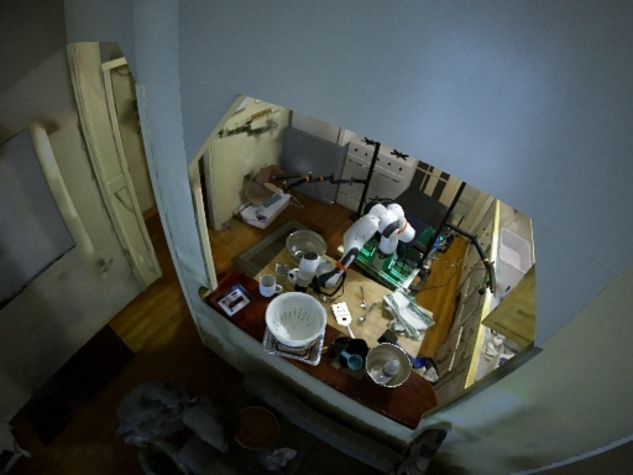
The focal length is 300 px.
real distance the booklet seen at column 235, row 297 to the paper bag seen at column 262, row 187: 1.92 m
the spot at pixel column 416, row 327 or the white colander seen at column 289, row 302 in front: the white colander seen at column 289, row 302
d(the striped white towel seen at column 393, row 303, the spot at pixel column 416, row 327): 0.20 m
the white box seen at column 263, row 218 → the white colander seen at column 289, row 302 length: 2.07 m
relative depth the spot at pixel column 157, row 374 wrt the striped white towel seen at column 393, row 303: 0.32 m
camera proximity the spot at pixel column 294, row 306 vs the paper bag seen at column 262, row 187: the spot at pixel column 294, row 306
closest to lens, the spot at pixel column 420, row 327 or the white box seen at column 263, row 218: the spot at pixel column 420, row 327
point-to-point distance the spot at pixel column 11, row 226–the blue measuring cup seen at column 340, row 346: 2.04 m
